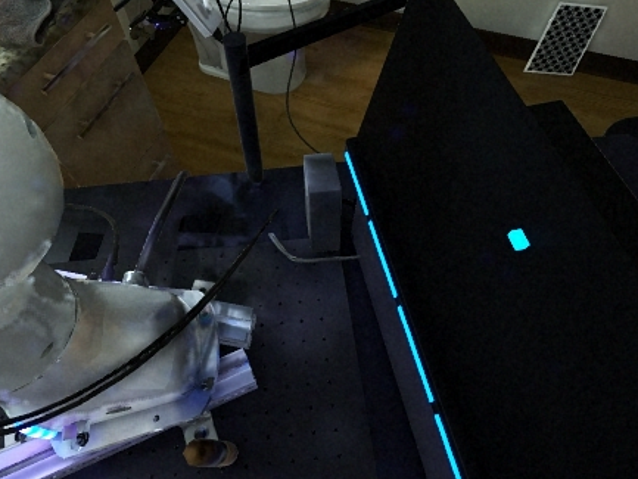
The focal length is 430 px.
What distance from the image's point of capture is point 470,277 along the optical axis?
34.5 cm

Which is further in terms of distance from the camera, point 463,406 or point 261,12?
point 261,12

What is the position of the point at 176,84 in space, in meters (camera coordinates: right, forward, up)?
(-0.607, 1.764, 0.657)

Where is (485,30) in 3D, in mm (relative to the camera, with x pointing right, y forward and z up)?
(696, 1802, 882)

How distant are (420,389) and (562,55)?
5.939ft

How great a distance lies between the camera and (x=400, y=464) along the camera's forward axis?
19.74 inches

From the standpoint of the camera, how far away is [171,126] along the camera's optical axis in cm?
165.6

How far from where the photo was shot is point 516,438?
1.049 feet

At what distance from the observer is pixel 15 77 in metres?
0.647

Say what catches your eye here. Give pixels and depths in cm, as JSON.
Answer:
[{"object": "black electronic equipment", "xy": [542, 270], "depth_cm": 27.4}, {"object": "grey box", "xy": [327, 207], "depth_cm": 53.5}, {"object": "drawer", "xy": [124, 103], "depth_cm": 96.1}]

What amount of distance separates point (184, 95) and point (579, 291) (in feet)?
5.773

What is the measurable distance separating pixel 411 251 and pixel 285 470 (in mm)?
274

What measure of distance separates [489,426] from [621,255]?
0.179 m

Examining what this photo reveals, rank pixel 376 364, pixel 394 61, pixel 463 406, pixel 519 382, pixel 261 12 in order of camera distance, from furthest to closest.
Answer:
1. pixel 261 12
2. pixel 376 364
3. pixel 394 61
4. pixel 463 406
5. pixel 519 382

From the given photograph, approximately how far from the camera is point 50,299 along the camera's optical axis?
1.068 ft

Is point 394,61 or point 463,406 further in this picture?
point 394,61

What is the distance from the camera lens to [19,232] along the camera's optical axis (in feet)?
0.609

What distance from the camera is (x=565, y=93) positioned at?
176.7 cm
